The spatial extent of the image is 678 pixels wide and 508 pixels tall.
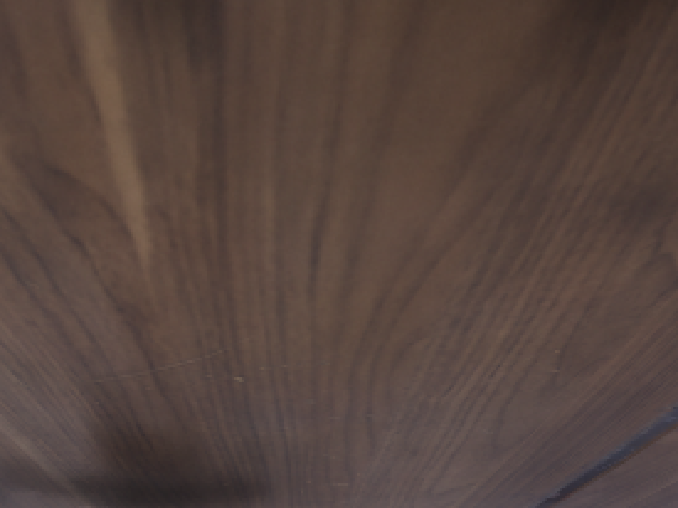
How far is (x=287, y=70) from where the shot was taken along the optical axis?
0.147 meters

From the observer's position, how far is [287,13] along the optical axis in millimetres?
134

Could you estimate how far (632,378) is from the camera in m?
0.312

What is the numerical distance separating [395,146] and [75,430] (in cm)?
26.2

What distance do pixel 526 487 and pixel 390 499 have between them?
0.096 meters

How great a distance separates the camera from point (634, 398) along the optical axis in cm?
33.7

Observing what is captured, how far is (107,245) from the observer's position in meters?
0.202

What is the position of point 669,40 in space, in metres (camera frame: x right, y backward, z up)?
(0.068, -0.140, 0.044)

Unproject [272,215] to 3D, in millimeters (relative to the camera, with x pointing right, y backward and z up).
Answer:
(-17, -192, 10)

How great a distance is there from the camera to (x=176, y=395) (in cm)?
31.0

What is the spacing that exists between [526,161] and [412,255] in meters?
0.050

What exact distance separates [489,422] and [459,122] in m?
0.229

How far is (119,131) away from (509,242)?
11.1 cm

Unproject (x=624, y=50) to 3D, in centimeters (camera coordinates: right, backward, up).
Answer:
(5.9, -14.3, 4.2)

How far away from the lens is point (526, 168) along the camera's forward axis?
0.178 meters

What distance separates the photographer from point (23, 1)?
125 millimetres

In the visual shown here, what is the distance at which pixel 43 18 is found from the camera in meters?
0.129
